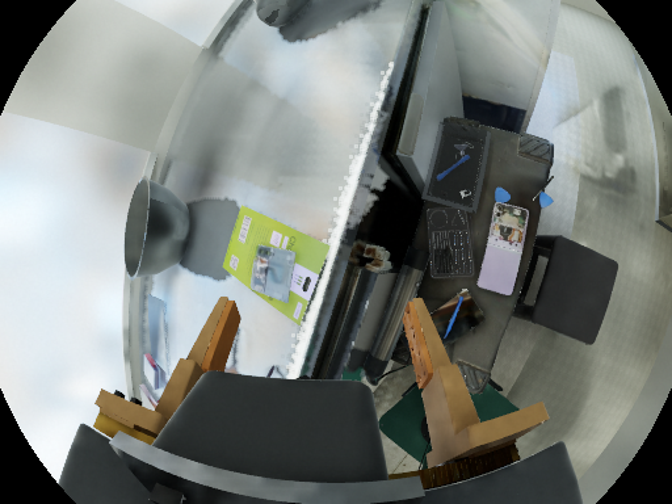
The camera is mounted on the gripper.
The extra depth of the grey rectangular panel seen at (424, 99) over point (340, 502) is thirty-three centimetres.
From the viewpoint of this photo, point (466, 106) is eighty-three centimetres away.
The distance from the camera to the grey round container seen at (158, 218) is thirty-eight centimetres.
Measured from the camera, the green card seen at (236, 259) is thirty-nine centimetres away.
The image puts the shallow rectangular tray seen at (450, 184) at a depth of forty-five centimetres.
The estimated depth of the folding phone seen at (508, 259) from the camera is thirty-eight centimetres.
Point (166, 208) lies at roughly forty centimetres from the camera.
